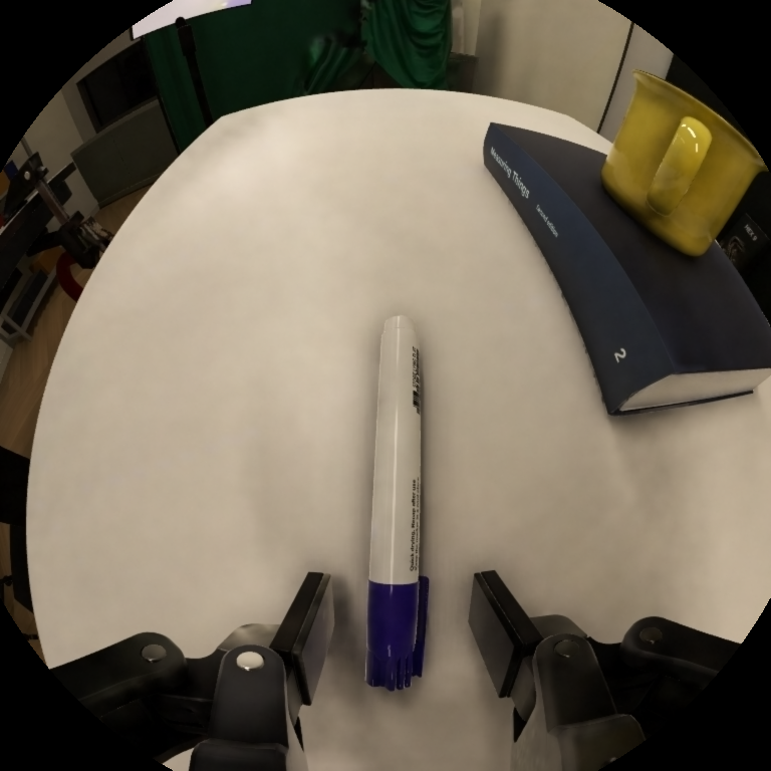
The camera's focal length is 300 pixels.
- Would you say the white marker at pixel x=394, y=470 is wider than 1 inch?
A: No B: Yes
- A
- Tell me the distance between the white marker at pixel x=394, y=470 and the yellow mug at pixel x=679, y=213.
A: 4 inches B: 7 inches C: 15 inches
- B
